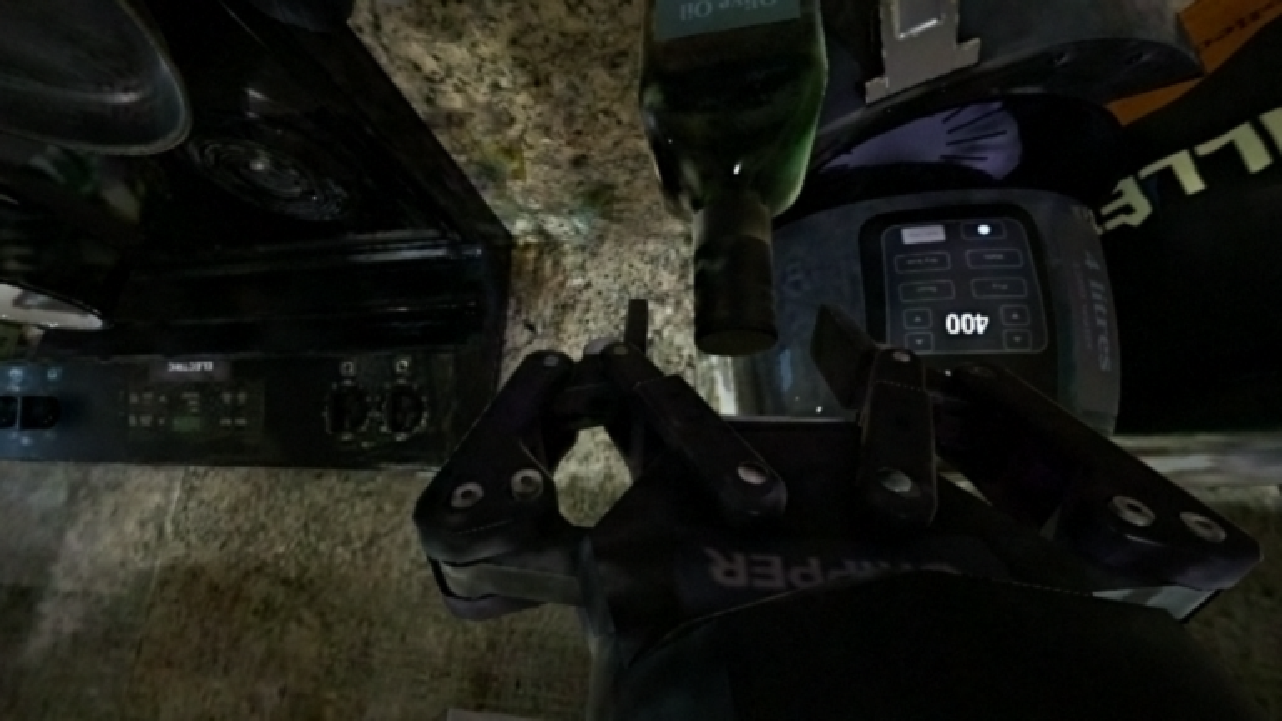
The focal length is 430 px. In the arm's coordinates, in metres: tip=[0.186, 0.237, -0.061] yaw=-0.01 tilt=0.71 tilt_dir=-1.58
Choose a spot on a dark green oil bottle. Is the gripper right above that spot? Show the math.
Dark green oil bottle: at (706, 161)
Spot straight below the gripper: (727, 283)
Error right in the picture: about -0.011 m
Error up in the picture: about 0.022 m
Picture right, in the arm's axes = (cos(yaw), sin(yaw)) = (cos(-0.01), sin(-0.01)) = (1.000, -0.010)
Picture up, in the arm's axes = (-sin(yaw), cos(yaw)) = (0.010, 1.000)
Move = error right * picture right + error up * picture up = -0.011 * (1.000, -0.010) + 0.022 * (0.010, 1.000) = (-0.011, 0.022) m
Goal = tip + move = (0.186, 0.237) + (-0.011, 0.022) = (0.175, 0.259) m
Distance to move = sqrt((-0.011)^2 + 0.022^2) = 0.025 m
Lined up (within 0.02 m)? 0.025 >= 0.02, so no
